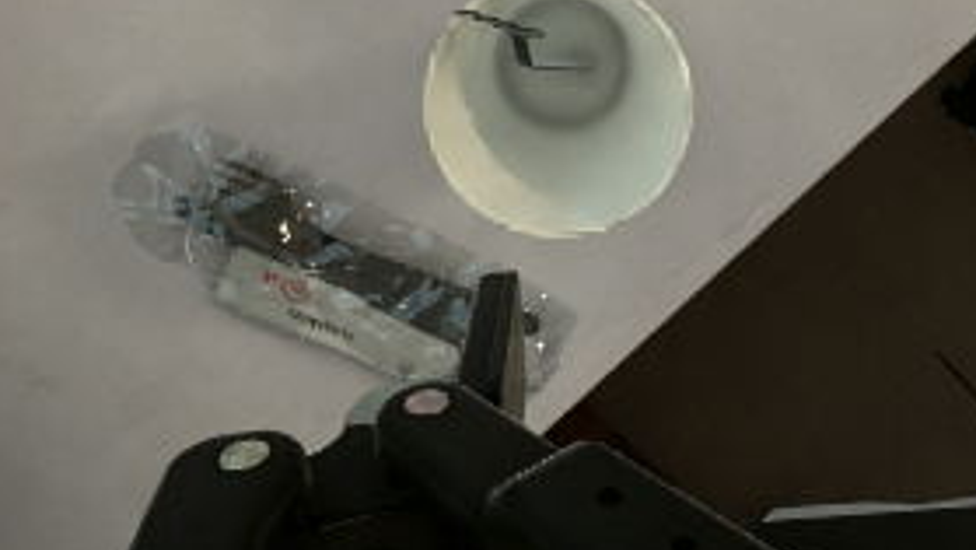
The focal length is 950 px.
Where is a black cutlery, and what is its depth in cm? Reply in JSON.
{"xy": [418, 303], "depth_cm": 41.0}
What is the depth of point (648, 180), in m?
0.32
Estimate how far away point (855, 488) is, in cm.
145.9
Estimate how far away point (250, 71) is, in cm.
40.2
